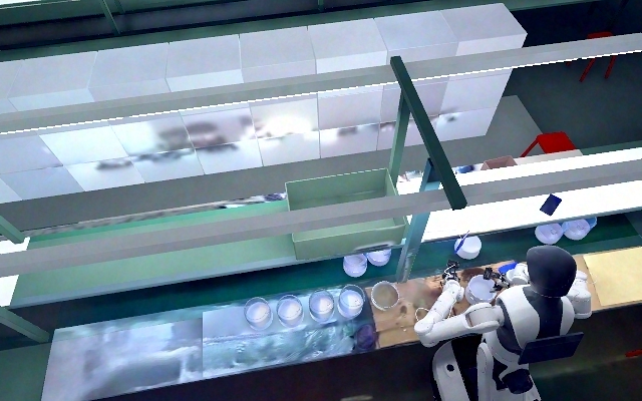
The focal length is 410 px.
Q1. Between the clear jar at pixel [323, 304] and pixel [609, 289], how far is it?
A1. 5.9 feet

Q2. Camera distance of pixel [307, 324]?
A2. 8.1 feet

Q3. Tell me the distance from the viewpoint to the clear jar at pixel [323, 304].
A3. 8.3 feet

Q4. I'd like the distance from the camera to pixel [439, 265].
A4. 8.8 feet

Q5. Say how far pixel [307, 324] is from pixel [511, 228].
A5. 4.3 feet

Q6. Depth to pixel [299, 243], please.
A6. 6.9 feet

